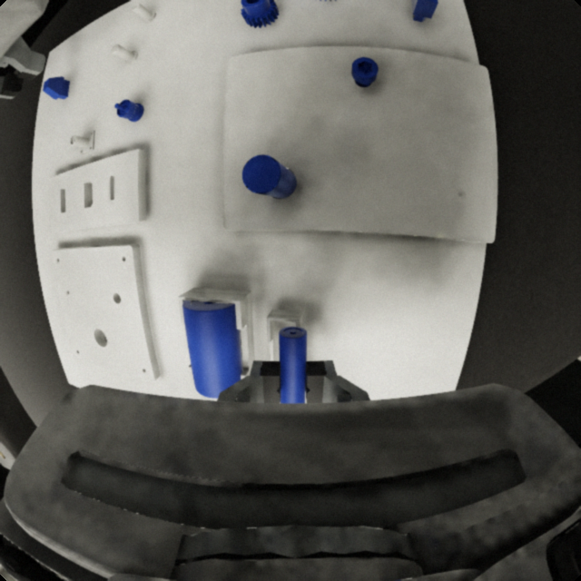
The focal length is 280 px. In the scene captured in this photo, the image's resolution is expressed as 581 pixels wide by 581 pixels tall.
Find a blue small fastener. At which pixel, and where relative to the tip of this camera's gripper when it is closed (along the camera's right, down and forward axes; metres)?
[365,66], offset (0.035, -0.153, -0.048)

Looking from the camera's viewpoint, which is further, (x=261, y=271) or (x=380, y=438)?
(x=261, y=271)

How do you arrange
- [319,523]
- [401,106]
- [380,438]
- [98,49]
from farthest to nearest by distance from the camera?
1. [98,49]
2. [401,106]
3. [380,438]
4. [319,523]

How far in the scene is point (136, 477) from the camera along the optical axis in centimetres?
6.1

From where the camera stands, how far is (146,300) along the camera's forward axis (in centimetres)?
18.7

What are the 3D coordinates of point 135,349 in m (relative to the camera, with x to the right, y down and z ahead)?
(-0.121, 0.047, 0.193)

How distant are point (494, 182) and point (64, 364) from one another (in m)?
0.412

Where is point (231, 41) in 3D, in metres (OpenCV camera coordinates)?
(-0.037, -0.159, 0.126)

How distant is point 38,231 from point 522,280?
0.413m

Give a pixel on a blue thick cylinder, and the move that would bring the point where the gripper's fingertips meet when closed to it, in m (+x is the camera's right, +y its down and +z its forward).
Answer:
(219, 353), offset (-0.041, -0.009, 0.000)

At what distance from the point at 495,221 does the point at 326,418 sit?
0.431 feet

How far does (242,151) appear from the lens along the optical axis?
0.135 metres

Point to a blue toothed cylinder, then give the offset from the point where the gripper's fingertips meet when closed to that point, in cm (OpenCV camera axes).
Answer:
[253,13], offset (-2.3, -20.9, -4.3)

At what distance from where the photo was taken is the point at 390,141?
4.74 inches

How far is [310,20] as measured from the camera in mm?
115

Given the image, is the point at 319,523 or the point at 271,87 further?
the point at 271,87

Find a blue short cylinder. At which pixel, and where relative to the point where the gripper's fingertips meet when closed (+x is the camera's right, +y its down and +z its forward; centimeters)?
(256, 176), offset (-1.5, -8.9, -4.8)

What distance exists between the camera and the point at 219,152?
0.150 meters

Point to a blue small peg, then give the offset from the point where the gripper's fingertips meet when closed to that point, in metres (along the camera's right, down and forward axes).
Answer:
(61, 90), offset (-0.203, -0.220, -0.010)

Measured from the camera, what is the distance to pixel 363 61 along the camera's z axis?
0.321 ft

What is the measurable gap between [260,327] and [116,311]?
4.53 inches

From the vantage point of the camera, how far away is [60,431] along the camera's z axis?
67 mm
